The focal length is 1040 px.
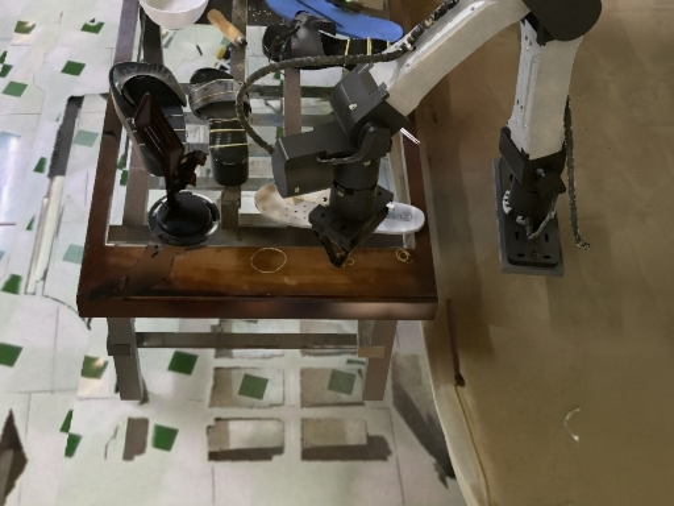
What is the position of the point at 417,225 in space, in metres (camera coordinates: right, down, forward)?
(0.111, -0.037, 1.423)

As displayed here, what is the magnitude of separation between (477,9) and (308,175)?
26.5 cm

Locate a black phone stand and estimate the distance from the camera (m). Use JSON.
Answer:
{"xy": [153, 129], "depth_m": 1.294}

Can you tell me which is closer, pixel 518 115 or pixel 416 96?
pixel 416 96

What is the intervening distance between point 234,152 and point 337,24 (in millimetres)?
372

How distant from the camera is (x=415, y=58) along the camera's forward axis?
44.51 inches

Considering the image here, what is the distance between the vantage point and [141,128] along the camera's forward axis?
1269 millimetres

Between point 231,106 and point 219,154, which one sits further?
point 231,106

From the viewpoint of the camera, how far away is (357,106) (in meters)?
1.153

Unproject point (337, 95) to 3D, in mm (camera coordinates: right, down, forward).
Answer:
(1, -179, 1178)

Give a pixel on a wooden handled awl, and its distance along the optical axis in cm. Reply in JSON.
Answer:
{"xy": [225, 27], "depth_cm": 166.2}

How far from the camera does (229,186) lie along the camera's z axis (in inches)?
57.47

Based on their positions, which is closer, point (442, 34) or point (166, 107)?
point (442, 34)

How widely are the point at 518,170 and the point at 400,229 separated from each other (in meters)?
0.182

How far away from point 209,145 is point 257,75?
309 mm

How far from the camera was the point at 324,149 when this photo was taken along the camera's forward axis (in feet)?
3.890

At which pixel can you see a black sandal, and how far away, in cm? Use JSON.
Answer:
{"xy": [221, 120], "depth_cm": 150.0}

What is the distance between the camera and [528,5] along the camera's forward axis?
1.090 m

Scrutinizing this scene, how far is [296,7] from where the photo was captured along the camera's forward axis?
1.724 meters

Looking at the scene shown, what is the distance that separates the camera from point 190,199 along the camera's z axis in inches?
56.02
